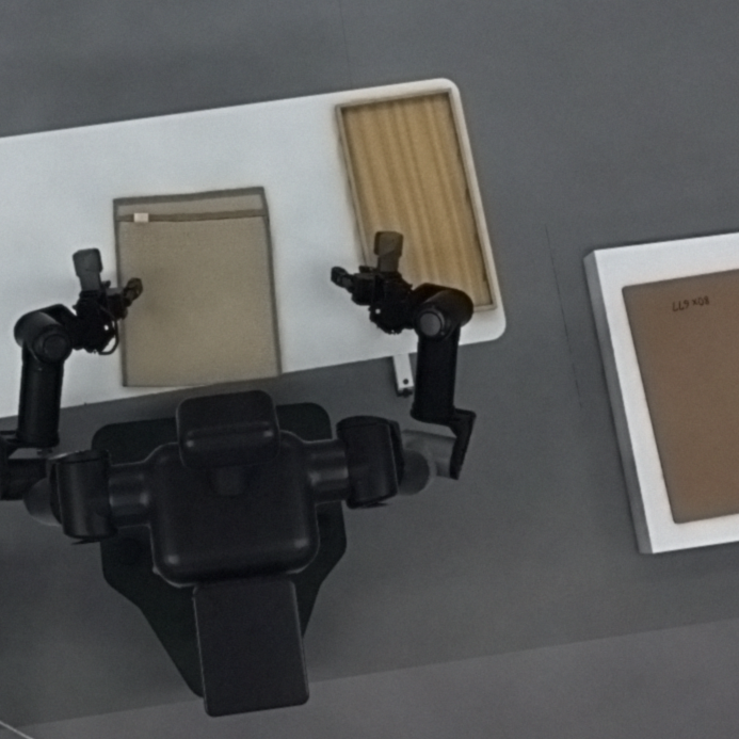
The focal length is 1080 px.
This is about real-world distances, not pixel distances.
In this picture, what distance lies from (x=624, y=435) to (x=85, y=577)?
1550 mm

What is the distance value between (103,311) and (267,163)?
53.8cm

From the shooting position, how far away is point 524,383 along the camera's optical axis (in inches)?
124.12

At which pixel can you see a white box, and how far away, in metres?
(635, 421), 3.081 metres

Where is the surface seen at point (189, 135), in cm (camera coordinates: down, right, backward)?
(-50.7, -39.1, -230.7)

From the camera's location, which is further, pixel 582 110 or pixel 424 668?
pixel 582 110

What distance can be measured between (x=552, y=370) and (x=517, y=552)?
20.96 inches

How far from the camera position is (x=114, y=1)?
3.161 m

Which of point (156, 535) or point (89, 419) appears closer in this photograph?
point (156, 535)

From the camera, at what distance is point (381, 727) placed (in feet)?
9.651

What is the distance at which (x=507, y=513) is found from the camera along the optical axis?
308.5 centimetres

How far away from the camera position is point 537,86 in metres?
3.307

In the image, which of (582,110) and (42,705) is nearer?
(42,705)

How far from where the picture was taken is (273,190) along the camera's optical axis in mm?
2317

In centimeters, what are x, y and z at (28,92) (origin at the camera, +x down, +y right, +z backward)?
(-81.5, -100.1, -307.9)

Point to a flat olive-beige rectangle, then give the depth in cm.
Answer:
(198, 331), 223.9 cm

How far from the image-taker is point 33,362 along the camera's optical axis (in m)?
1.881

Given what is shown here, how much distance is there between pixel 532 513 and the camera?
3.096m

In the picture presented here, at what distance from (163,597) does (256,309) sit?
80.8 centimetres
